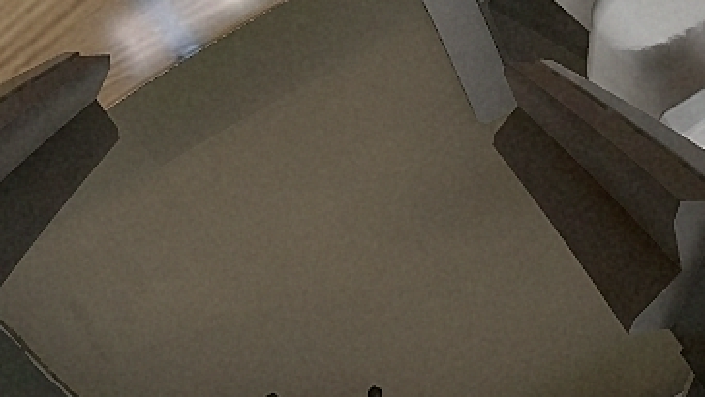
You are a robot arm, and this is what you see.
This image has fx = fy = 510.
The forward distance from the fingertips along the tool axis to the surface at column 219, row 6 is eighteen centimetres.
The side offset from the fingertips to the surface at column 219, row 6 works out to five centimetres to the left.
